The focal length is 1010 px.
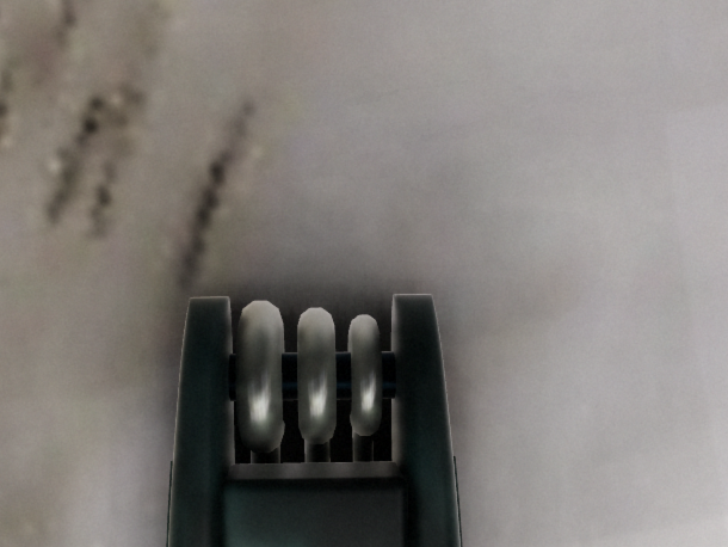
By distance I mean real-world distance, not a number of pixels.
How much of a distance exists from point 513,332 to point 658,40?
0.050 metres

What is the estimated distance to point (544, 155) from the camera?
15.5 centimetres

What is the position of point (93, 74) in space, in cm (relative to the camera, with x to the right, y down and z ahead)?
(-4.1, -3.0, 15.1)

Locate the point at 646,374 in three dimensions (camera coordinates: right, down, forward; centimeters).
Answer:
(4.4, 1.6, 15.8)

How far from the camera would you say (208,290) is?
154 millimetres

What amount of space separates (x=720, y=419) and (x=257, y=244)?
77 mm

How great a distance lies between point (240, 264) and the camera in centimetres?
15.4

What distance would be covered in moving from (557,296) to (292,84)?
0.052 meters

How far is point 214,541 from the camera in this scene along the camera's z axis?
132mm

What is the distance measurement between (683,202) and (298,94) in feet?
0.201

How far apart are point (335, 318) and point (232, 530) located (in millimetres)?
38

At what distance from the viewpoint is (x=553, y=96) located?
0.508 feet

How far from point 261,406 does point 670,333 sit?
0.067 meters

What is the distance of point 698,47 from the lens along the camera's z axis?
0.156 m

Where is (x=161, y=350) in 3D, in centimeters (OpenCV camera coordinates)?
(-3.1, 1.2, 15.4)

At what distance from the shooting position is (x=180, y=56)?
0.151 metres

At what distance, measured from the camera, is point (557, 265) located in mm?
156

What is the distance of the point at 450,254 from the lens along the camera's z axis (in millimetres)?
155
